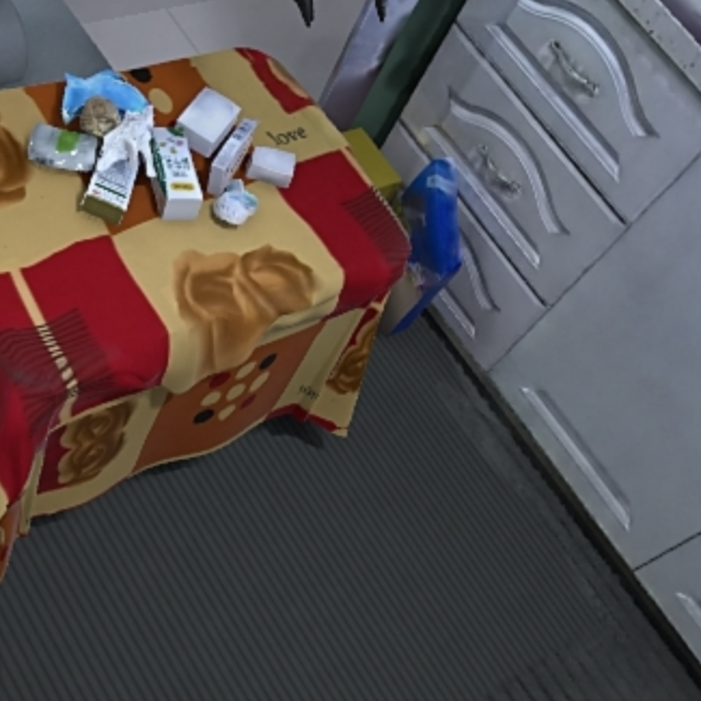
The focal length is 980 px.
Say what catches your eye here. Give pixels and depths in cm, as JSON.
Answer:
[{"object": "drawer", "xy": [600, 119], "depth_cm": 161.6}]

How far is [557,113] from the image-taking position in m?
1.670

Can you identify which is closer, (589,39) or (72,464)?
(72,464)

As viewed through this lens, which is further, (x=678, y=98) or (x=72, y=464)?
(x=678, y=98)

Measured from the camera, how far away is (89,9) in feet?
7.253

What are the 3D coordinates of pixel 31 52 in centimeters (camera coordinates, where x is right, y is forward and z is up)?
(-55.7, 169.4, 51.5)

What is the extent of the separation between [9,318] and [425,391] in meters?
1.040

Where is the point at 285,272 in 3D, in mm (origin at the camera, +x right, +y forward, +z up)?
(-88, 1292, 100)

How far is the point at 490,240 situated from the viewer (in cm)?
185.6

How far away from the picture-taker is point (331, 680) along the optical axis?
1556 millimetres

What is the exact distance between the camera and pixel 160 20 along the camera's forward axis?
7.483ft

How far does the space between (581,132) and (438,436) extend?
606 millimetres

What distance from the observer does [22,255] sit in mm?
1143

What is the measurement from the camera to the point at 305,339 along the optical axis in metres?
1.437

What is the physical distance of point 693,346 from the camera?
5.293ft

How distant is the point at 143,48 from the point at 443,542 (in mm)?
1270

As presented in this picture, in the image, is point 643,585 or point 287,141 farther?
point 643,585

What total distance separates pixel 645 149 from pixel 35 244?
929 millimetres
